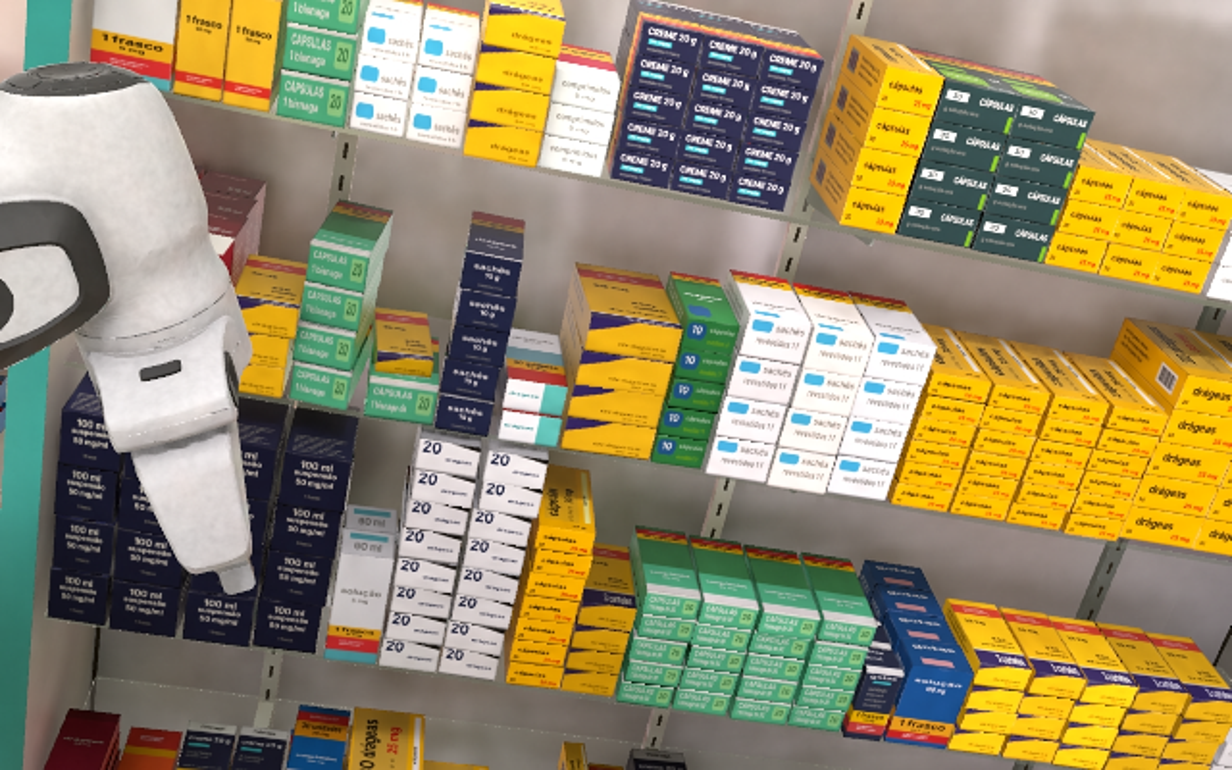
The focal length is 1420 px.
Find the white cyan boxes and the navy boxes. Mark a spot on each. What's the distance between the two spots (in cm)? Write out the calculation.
White cyan boxes: at (436, 101), depth ≈ 112.6 cm
Navy boxes: at (503, 262), depth ≈ 118.6 cm
Difference in the image plane ≈ 13.2 cm
Depth difference = 118.6 - 112.6 = 6.0 cm
Distance = sqrt(difference in the image plane^2 + depth difference^2) = sqrt(13.2^2 + 6.0^2) = 14.5 cm
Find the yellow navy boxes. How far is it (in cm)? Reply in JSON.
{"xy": [613, 382], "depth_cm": 124.2}
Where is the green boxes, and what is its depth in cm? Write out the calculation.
Location: (322, 372)
Edges: (321, 405), (356, 202)
Apparent size = sqrt((356 - 321)^2 + (405 - 202)^2) = 206 px
Real size ≈ 18.9 cm
Distance from the camera = focal length * real size / apparent size = 1420 * 18.9 / 206 = 130.3 cm
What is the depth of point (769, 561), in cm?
143.0
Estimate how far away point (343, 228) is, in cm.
122.6
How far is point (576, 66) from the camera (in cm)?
115.0
